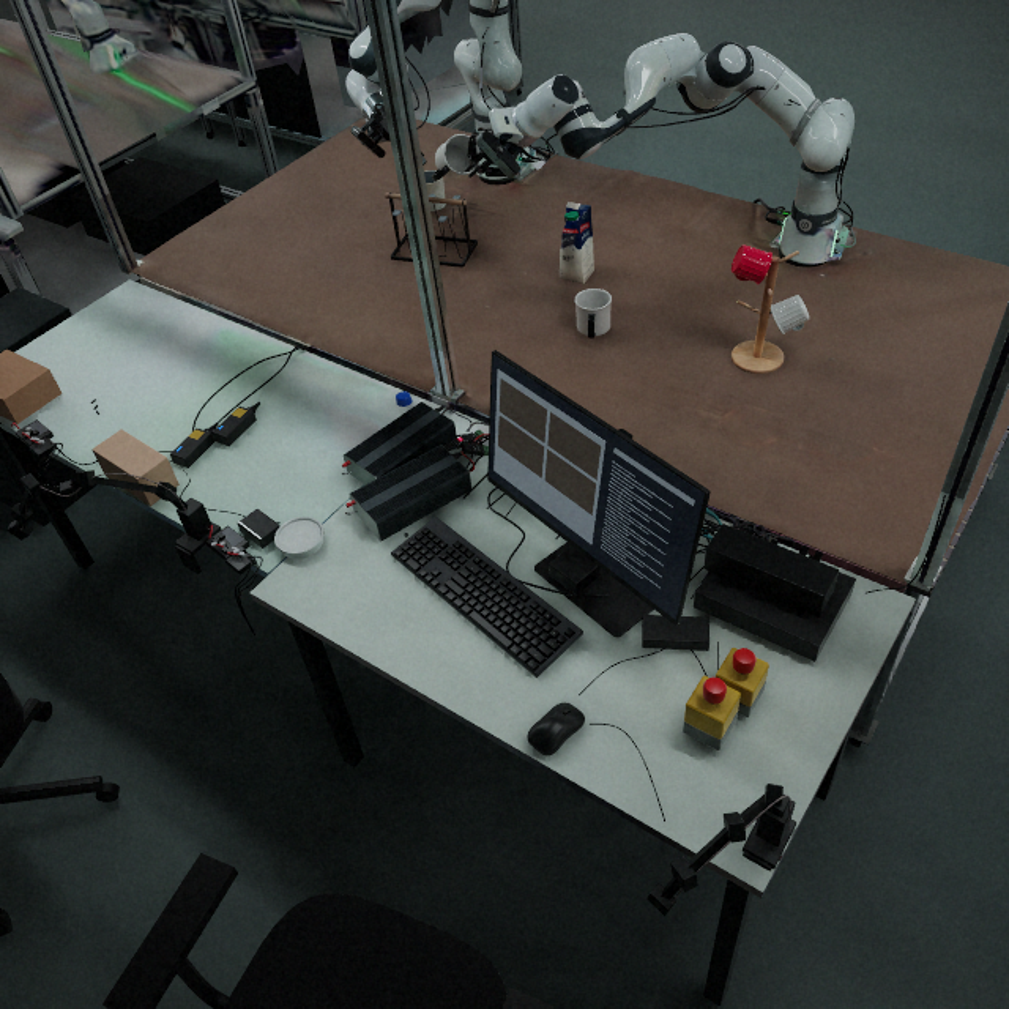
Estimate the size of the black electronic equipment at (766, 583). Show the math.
True size ≈ 26.9 cm
Opposite edges: (704, 556), (840, 616)
Apparent size = √((840 − 704)² + (616 − 556)²) = 149 px
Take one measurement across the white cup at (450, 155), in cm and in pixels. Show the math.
True size ≈ 9.4 cm
Opposite edges: (445, 141), (458, 177)
Apparent size = √((458 − 445)² + (177 − 141)²) = 38 px
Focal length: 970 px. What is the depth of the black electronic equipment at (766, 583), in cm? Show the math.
Depth = focal length × true size / apparent size = 970 × 26.9 / 149 = 175.1 cm
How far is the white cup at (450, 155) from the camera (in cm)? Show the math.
Depth = focal length × true size / apparent size = 970 × 9.4 / 38 = 239.9 cm
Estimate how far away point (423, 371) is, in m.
2.461
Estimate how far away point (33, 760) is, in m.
2.620
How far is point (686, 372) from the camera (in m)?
2.374
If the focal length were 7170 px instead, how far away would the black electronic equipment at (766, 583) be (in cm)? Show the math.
Depth = focal length × true size / apparent size = 7170 × 26.9 / 149 = 1294.4 cm
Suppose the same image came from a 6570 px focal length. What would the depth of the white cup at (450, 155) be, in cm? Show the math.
Depth = focal length × true size / apparent size = 6570 × 9.4 / 38 = 1625.2 cm
